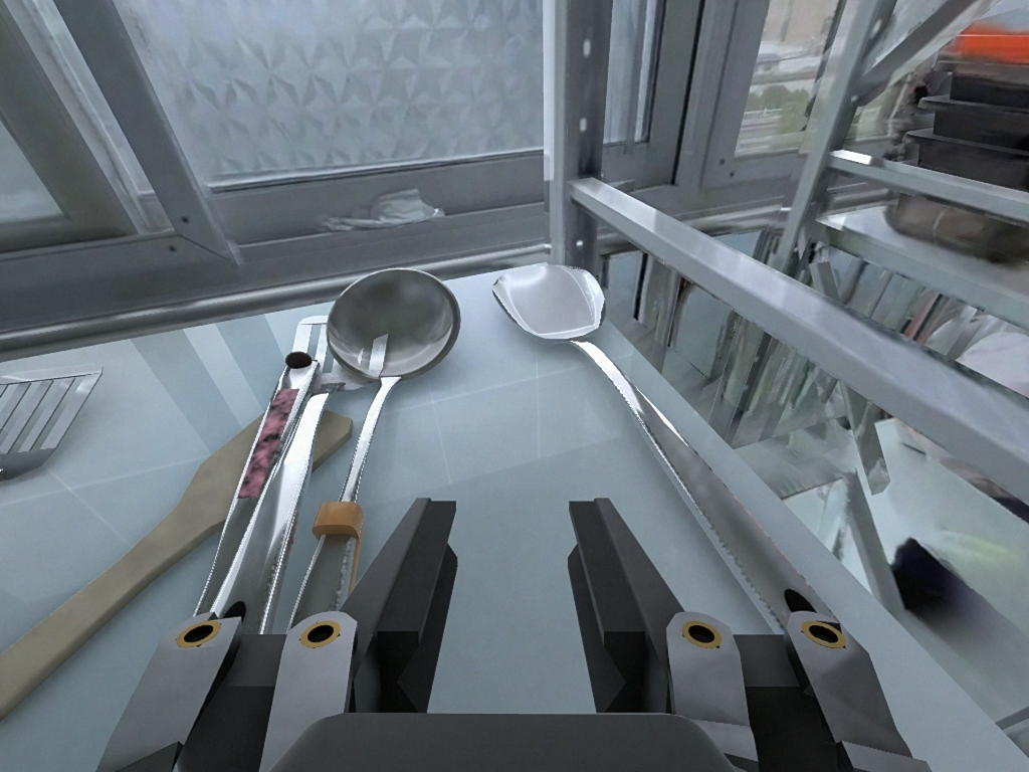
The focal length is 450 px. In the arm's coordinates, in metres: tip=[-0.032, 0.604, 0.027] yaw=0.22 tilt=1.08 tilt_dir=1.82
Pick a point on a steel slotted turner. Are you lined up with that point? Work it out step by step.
Steel slotted turner: at (18, 463)
Spot straight below the gripper: (523, 657)
Offset right in the picture ~ -0.328 m
Offset up in the picture ~ 0.116 m
Picture right, in the arm's axes = (cos(yaw), sin(yaw)) = (cos(0.22), sin(0.22)) = (0.976, 0.218)
Picture up, in the arm's axes = (-sin(yaw), cos(yaw)) = (-0.218, 0.976)
Move = offset right * picture right + offset up * picture up = -0.328 * (0.976, 0.218) + 0.116 * (-0.218, 0.976) = (-0.345, 0.042) m
Target = tip + move = (-0.032, 0.604) + (-0.345, 0.042) = (-0.377, 0.646) m
Distance to move = sqrt((-0.345)**2 + 0.042**2) = 0.348 m
Lined up (within 0.02 m)? 0.348 >= 0.02, so no
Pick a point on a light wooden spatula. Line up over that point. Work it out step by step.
Light wooden spatula: at (48, 652)
Spot straight below the gripper: (523, 657)
Offset right in the picture ~ -0.210 m
Offset up in the picture ~ 0.002 m
Picture right, in the arm's axes = (cos(yaw), sin(yaw)) = (cos(0.22), sin(0.22)) = (0.976, 0.218)
Picture up, in the arm's axes = (-sin(yaw), cos(yaw)) = (-0.218, 0.976)
Move = offset right * picture right + offset up * picture up = -0.210 * (0.976, 0.218) + 0.002 * (-0.218, 0.976) = (-0.205, -0.044) m
Target = tip + move = (-0.032, 0.604) + (-0.205, -0.044) = (-0.237, 0.560) m
Distance to move = sqrt((-0.205)**2 + (-0.044)**2) = 0.210 m
Lined up before moving (within 0.02 m)? 0.210 >= 0.02, so no
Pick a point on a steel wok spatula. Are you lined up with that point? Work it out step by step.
Steel wok spatula: at (553, 295)
Spot straight below the gripper: (523, 657)
Offset right in the picture ~ 0.032 m
Offset up in the picture ~ 0.300 m
Picture right, in the arm's axes = (cos(yaw), sin(yaw)) = (cos(0.22), sin(0.22)) = (0.976, 0.218)
Picture up, in the arm's axes = (-sin(yaw), cos(yaw)) = (-0.218, 0.976)
Move = offset right * picture right + offset up * picture up = 0.032 * (0.976, 0.218) + 0.300 * (-0.218, 0.976) = (-0.034, 0.300) m
Target = tip + move = (-0.032, 0.604) + (-0.034, 0.300) = (-0.066, 0.904) m
Distance to move = sqrt((-0.034)**2 + 0.300**2) = 0.302 m
Lined up (within 0.02 m)? 0.302 >= 0.02, so no
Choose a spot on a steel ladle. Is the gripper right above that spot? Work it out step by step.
Steel ladle: at (420, 309)
Spot straight below the gripper: (523, 657)
Offset right in the picture ~ -0.084 m
Offset up in the picture ~ 0.265 m
Picture right, in the arm's axes = (cos(yaw), sin(yaw)) = (cos(0.22), sin(0.22)) = (0.976, 0.218)
Picture up, in the arm's axes = (-sin(yaw), cos(yaw)) = (-0.218, 0.976)
Move = offset right * picture right + offset up * picture up = -0.084 * (0.976, 0.218) + 0.265 * (-0.218, 0.976) = (-0.140, 0.240) m
Target = tip + move = (-0.032, 0.604) + (-0.140, 0.240) = (-0.172, 0.844) m
Distance to move = sqrt((-0.140)**2 + 0.240**2) = 0.278 m
Lined up (within 0.02 m)? 0.278 >= 0.02, so no
